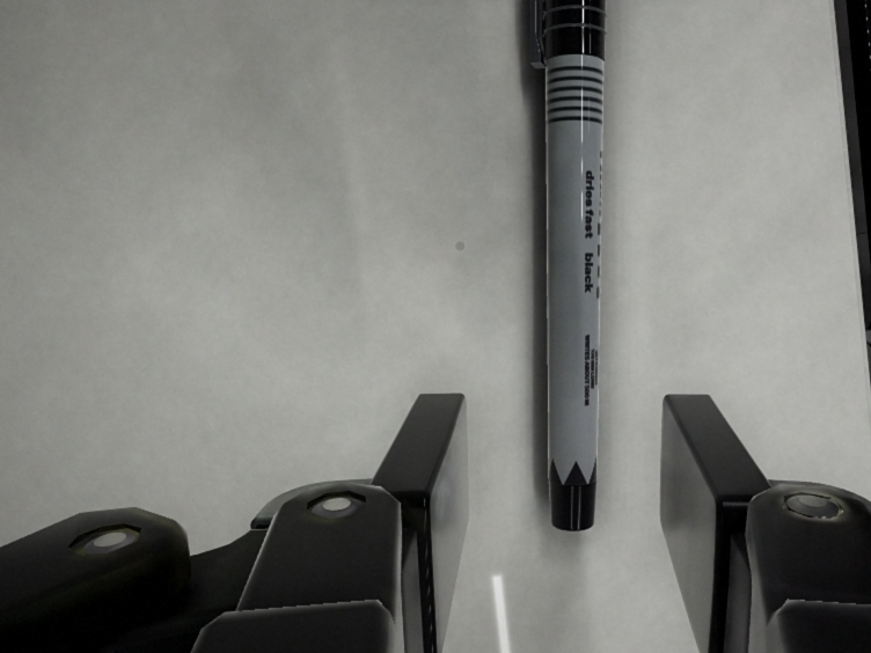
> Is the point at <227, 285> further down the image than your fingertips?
No.
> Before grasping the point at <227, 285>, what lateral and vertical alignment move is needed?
The planar move that aligns the end effector with the point at <227, 285> is 0.067m to the left and 0.019m up.
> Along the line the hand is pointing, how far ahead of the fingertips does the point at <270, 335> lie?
The gripper's remaining advance to be level with the point at <270, 335> is 0.039m.
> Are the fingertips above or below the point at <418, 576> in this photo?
In the photo, the fingertips are above the point at <418, 576>.
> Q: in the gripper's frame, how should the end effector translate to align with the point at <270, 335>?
For a straight-on approach to the point at <270, 335>, shift the end effector 0.059m to the left and 0.009m up.
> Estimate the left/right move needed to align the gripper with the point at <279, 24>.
The lateral offset of the point at <279, 24> from the gripper fingertips is 0.056m to the left.
